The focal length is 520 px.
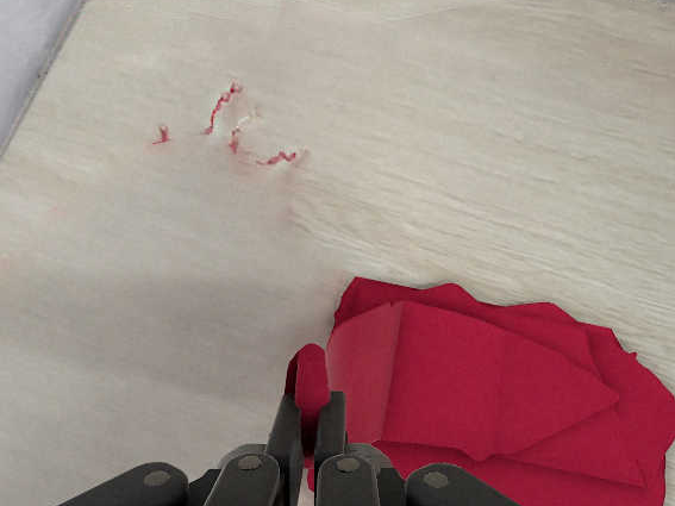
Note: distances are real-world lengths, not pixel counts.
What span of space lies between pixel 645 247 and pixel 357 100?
0.206m

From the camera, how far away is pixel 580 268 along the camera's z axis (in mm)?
320

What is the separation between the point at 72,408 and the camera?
1.035 ft

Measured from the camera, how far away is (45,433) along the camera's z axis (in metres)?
0.313

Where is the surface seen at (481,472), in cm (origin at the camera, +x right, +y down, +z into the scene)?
(8.0, 12.1, 29.1)

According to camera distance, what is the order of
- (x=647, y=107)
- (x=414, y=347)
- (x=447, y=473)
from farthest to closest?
(x=647, y=107) → (x=414, y=347) → (x=447, y=473)

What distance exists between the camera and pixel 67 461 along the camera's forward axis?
309 millimetres

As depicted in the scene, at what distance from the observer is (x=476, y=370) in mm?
290

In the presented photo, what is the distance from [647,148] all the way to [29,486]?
0.431 metres

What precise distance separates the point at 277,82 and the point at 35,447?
0.273 meters

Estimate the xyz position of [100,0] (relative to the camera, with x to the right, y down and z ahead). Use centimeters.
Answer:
(-17.3, -18.5, 38.0)

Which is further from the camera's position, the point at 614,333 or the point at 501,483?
the point at 614,333

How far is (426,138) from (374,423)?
0.610 ft

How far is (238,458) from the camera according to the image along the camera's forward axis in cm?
11.6

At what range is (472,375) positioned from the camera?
28.9 cm

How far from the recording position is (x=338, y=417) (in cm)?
13.9

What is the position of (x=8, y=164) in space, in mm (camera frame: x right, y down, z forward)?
(-221, -60, 353)

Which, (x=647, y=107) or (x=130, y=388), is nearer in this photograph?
(x=130, y=388)

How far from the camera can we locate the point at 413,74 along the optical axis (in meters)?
0.355

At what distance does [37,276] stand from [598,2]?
0.421m

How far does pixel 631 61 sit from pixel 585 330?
190mm

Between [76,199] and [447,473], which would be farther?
[76,199]

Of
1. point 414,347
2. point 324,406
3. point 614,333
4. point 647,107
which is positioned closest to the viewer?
point 324,406
